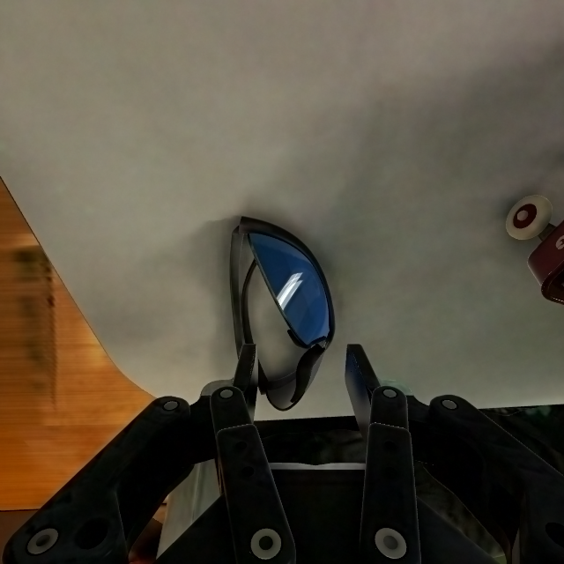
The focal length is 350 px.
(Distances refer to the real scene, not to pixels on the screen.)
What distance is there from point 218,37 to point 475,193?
0.427 feet

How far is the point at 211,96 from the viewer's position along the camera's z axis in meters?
0.138

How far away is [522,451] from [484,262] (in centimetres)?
11.9

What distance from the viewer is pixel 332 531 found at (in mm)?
79

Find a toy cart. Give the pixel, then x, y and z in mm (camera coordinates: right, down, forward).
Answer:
(545, 270), at (111, -5, 148)

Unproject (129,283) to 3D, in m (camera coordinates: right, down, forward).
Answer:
(-0.085, 0.001, 0.195)

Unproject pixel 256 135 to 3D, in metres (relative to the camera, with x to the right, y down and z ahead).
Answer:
(-0.011, -0.062, 0.148)

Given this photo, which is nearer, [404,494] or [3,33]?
[404,494]

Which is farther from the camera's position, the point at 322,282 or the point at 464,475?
the point at 322,282

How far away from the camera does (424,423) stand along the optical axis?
4.61 inches

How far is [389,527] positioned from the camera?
73mm

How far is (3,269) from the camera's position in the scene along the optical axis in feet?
3.543

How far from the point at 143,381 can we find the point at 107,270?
0.324ft

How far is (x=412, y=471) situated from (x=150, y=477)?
8.4cm

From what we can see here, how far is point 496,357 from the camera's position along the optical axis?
0.243 m

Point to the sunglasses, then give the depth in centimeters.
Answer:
[303, 281], 17.1 centimeters

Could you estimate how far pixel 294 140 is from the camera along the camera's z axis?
0.491 ft

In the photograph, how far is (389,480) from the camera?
0.277ft

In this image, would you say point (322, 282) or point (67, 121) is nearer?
point (67, 121)
